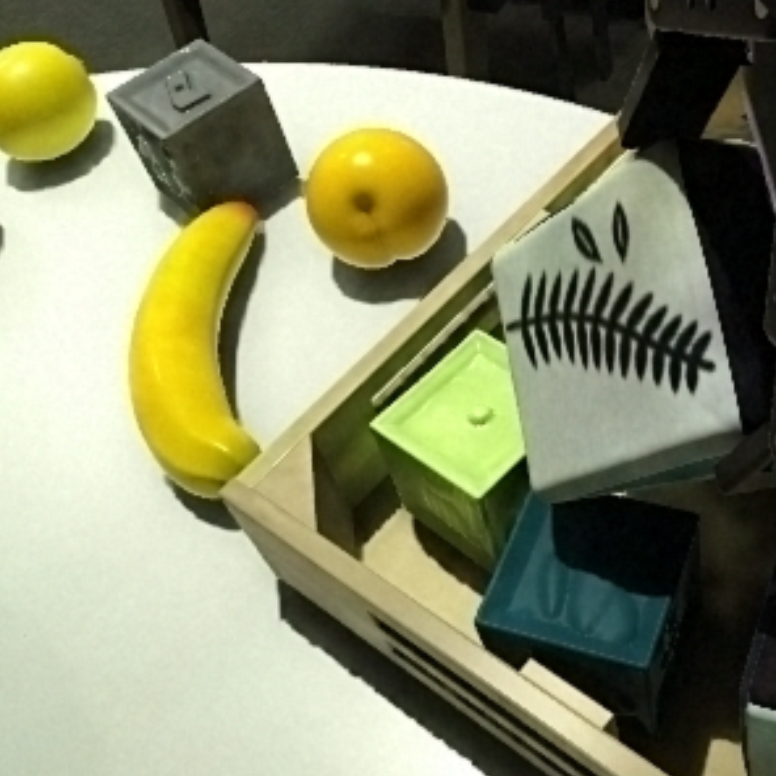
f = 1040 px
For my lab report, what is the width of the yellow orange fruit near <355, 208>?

6.0cm

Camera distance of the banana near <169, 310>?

42.5cm

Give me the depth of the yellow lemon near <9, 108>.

51.3cm

